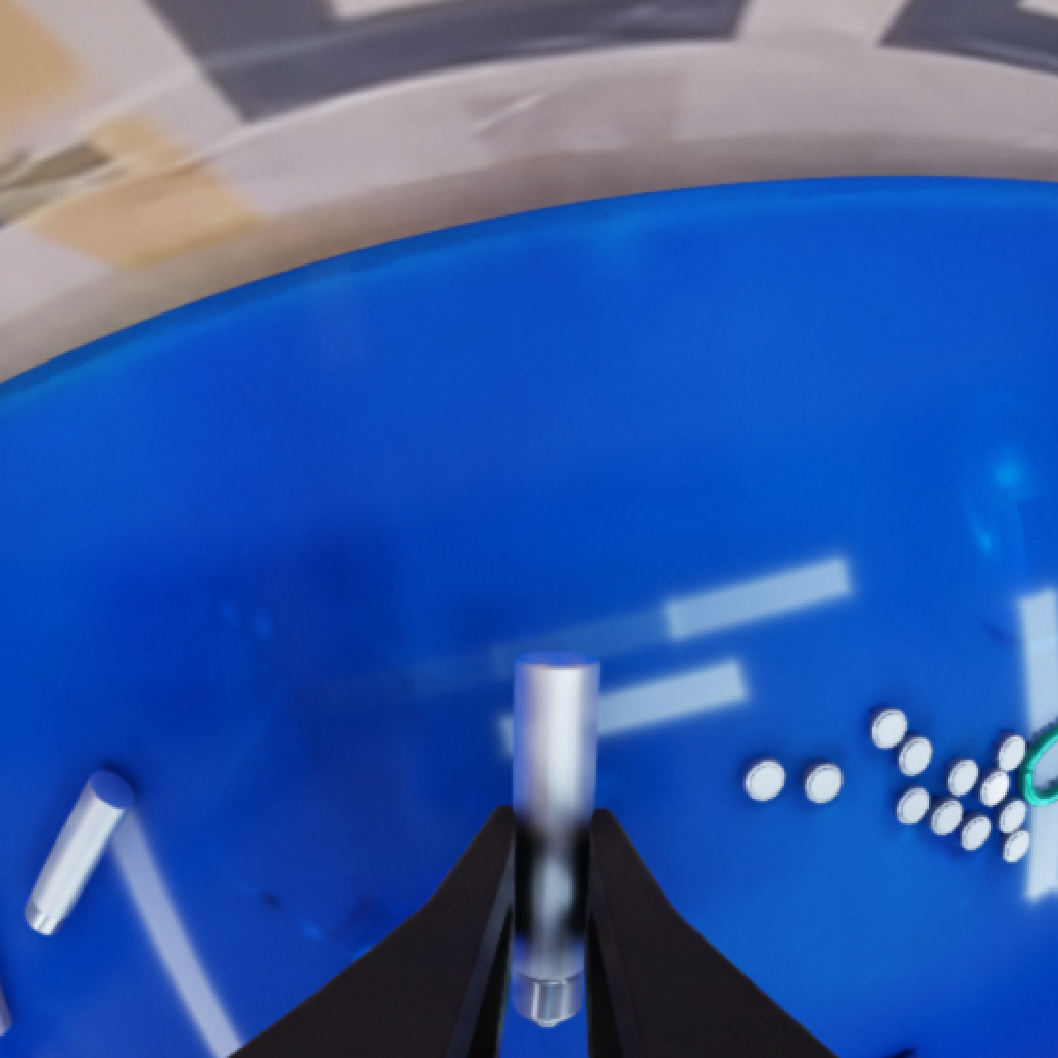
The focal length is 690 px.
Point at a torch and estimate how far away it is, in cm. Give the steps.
Position in the image: (556, 844)
Edges: (514, 814), (591, 817)
Size in pixels = sqrt((591 - 514)^2 + (817 - 814)^2) = 77 px
True size ≈ 1.1 cm
Depth = focal length * true size / size in pixels = 690 * 1.1 / 77 = 9.9 cm
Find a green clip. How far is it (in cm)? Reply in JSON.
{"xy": [1028, 773], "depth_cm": 13.4}
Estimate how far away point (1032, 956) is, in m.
0.14
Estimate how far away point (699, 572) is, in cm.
13.9
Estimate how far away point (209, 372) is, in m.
0.14
